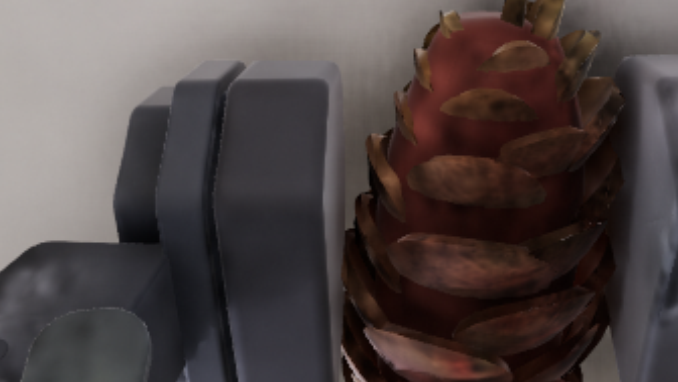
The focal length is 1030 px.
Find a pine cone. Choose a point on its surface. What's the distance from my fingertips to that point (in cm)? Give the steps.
Where the fingertips would meet: pixel (474, 112), depth: about 12.8 cm
Pine cone: pixel (479, 227), depth: about 11.2 cm
Ahead = object depth - fingertip depth = 11.2 - 12.8 = -1.6 cm
Right of the fingertips: about 0.0 cm
Down from the fingertips: about 1.2 cm
Straight-line distance = sqrt(ahead^2 + right^2 + down^2) = sqrt((-1.6)^2 + 0.0^2 + 1.2^2) = 2.0 cm
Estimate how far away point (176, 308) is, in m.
0.102
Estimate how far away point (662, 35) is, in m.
0.135
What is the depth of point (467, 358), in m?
0.113
